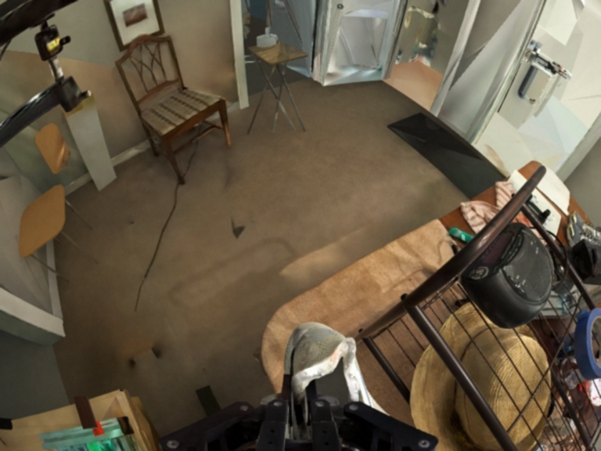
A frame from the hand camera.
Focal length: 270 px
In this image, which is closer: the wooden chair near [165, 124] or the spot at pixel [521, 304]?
The spot at pixel [521, 304]
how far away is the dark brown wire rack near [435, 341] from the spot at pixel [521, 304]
About 4.0 inches
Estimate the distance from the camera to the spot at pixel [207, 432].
About 3.8 inches
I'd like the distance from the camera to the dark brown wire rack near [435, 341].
About 8.6 inches
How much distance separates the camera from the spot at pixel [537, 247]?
About 9.0 inches
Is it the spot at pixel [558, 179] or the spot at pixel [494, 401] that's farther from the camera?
The spot at pixel [558, 179]
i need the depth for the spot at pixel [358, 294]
About 22.6 inches
